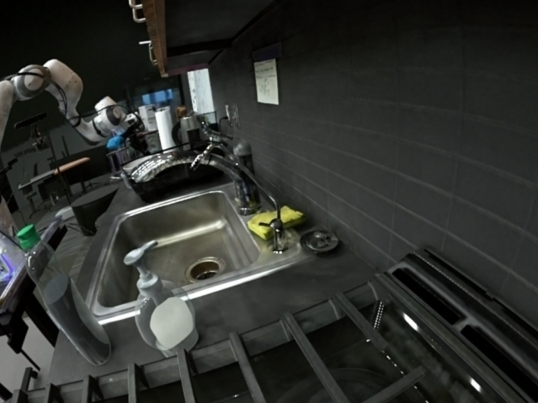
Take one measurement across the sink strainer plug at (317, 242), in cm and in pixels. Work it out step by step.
Physical size ≈ 7.7 cm
Opposite edges: (299, 242), (338, 242)
Size in the image = 338 - 299 = 39 px
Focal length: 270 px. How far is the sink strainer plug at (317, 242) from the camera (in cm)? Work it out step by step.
Distance = focal length · physical size / size in the image = 270 · 7.7 / 39 = 53.3 cm
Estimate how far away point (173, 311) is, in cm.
31.8
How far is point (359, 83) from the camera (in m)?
0.359
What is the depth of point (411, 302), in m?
0.258
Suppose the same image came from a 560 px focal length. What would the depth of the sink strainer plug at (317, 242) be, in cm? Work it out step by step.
Distance = focal length · physical size / size in the image = 560 · 7.7 / 39 = 110.6 cm
